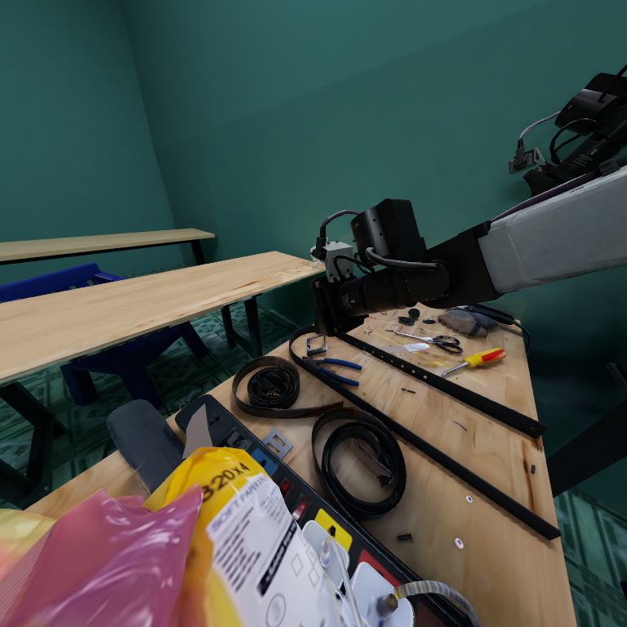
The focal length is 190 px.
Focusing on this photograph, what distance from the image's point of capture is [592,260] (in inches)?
4.50

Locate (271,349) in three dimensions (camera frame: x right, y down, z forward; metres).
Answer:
(-0.276, 0.233, 1.277)

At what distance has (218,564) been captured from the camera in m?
0.119

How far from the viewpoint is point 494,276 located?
0.147 m

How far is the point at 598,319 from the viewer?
20.79 inches

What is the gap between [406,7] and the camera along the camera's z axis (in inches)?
22.11

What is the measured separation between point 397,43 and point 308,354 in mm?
974

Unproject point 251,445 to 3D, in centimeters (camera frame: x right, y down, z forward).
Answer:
(-8.2, 17.6, 26.0)

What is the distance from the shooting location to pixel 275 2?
0.805 m

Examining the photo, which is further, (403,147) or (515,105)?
(403,147)

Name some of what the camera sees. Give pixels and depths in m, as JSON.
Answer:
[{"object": "black leather belt", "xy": [491, 492], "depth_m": 0.240}, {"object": "black handled scissors", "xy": [425, 339], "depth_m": 0.514}, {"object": "coiled black belt", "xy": [383, 460], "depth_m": 0.252}, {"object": "charger cable", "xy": [411, 589], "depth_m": 0.118}]

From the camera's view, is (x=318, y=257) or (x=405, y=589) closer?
(x=405, y=589)

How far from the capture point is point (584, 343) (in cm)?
56.0

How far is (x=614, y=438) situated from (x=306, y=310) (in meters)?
1.202

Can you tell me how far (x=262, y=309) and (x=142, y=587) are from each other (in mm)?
1674

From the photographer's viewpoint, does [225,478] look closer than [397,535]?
Yes

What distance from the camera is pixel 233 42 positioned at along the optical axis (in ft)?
3.302

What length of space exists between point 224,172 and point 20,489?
5.737 feet
